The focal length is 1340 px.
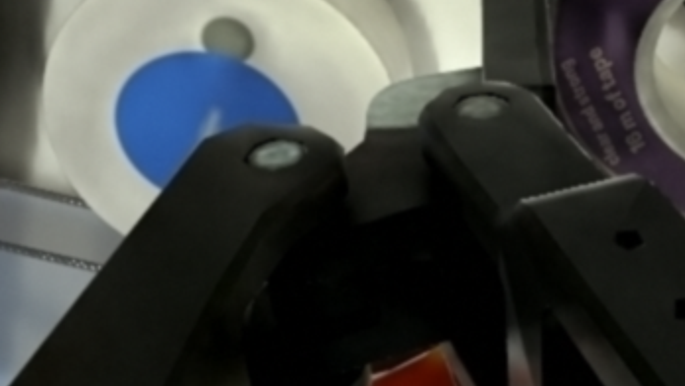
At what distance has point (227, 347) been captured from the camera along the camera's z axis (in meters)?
0.102

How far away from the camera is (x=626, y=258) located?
0.302ft

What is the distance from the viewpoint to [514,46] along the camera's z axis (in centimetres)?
13.7

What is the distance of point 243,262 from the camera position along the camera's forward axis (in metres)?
0.105

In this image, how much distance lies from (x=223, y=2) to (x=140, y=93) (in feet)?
0.070

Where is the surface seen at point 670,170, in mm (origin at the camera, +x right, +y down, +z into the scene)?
(39, -3, 157)

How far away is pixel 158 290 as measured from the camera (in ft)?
0.336

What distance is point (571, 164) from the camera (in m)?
0.110

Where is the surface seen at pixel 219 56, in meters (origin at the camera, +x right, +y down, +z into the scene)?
(-0.019, -0.021, 0.210)

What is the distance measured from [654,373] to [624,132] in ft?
0.253

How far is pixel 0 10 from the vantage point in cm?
23.6

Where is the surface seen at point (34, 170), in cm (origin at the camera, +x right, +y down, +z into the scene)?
(-5.6, -0.4, 25.1)

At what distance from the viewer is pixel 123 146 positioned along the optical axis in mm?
221

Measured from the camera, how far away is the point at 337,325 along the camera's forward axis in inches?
4.86
